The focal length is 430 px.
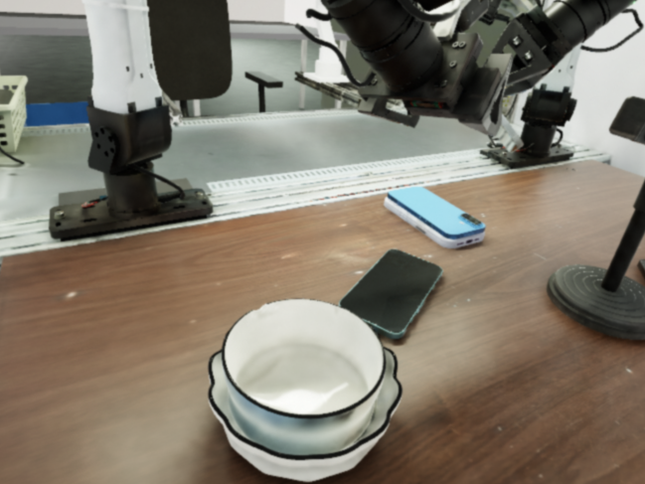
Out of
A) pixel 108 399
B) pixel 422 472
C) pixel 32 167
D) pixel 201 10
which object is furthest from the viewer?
pixel 201 10

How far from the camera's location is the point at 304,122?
1.05 metres

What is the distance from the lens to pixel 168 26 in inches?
71.80

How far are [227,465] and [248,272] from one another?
0.23 metres

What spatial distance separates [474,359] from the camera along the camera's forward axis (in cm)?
40.0

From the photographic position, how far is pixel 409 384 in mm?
369

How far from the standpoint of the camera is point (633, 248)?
44.2 cm

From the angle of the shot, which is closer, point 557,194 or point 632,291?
point 632,291

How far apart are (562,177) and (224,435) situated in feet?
2.63

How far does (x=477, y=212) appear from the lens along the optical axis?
67.7cm

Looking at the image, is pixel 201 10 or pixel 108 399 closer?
pixel 108 399

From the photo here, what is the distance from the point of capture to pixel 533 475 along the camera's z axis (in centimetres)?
30.7

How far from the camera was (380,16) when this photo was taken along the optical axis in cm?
31.0

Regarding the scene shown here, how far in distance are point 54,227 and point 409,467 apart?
477 millimetres

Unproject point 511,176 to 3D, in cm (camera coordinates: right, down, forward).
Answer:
(36.3, -12.7, 83.1)

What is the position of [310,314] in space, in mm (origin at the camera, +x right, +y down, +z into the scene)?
(-10, 60, 356)

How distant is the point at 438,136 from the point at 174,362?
0.85m

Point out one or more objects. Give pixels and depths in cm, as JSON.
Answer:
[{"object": "white scalloped bowl", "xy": [325, 463], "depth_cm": 26.2}, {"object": "pale green basket", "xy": [12, 112], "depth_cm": 73.5}]
